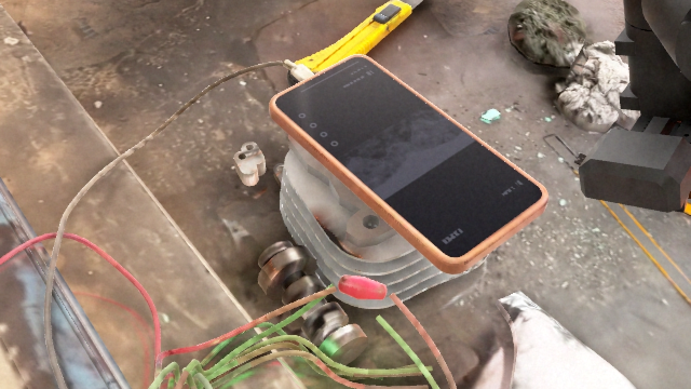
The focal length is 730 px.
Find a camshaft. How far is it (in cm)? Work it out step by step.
Position in the image: (281, 275)
Opposite edges: (258, 283), (316, 259)
Size in the image = √((316 − 258)² + (283 − 259)²) = 63 px
Real size ≈ 4.1 cm
Depth = focal length × real size ÷ size in the image = 730 × 4.1 ÷ 63 = 47.5 cm
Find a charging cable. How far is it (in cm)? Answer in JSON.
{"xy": [49, 289], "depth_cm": 38.2}
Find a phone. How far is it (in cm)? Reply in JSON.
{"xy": [407, 136], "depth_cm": 44.2}
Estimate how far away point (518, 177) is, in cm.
42.0
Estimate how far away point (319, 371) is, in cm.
43.5
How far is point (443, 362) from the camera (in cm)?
37.4
